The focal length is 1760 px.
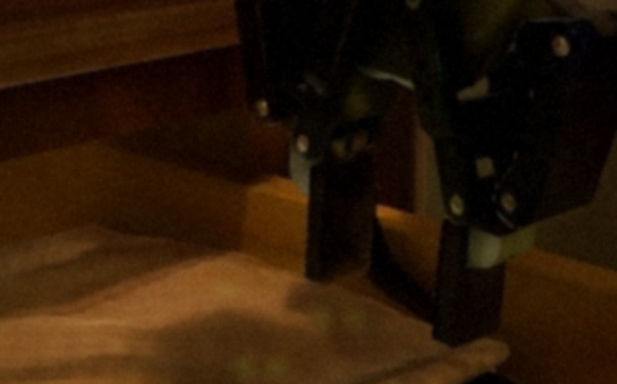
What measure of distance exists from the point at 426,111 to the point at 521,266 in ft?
0.299

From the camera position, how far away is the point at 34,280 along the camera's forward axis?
2.011 feet

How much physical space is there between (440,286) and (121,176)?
8.46 inches

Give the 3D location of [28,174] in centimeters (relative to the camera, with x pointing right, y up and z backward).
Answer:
(-11.1, 0.7, -71.3)

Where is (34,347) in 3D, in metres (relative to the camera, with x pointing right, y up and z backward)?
(-0.082, -0.046, -0.541)

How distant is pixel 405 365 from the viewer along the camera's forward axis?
20.65 inches

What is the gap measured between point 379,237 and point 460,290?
90mm

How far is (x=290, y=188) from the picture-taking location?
62.0cm

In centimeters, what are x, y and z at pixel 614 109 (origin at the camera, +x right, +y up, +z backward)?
(7.9, 2.1, -45.3)

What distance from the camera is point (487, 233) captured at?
0.475 m

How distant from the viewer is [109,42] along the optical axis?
55.4 centimetres

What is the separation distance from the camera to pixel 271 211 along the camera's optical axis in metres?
0.617

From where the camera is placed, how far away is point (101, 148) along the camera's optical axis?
0.677 metres

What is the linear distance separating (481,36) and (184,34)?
0.144 meters

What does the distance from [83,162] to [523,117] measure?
0.250m

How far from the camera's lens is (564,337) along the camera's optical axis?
0.534m

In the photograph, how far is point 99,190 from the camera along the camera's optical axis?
2.240 feet

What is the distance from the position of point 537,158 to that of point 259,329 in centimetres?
13.9
